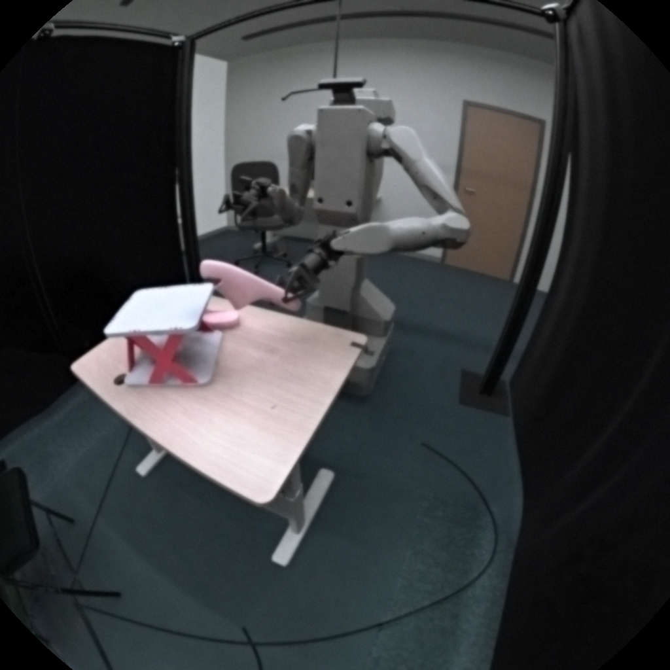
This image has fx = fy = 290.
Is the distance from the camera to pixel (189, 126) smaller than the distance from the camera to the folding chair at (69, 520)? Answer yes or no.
no
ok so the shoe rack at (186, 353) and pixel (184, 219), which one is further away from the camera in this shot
pixel (184, 219)
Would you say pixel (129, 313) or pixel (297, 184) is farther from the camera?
pixel (297, 184)
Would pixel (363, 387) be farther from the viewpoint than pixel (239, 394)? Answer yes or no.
yes
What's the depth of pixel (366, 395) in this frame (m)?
1.45 m
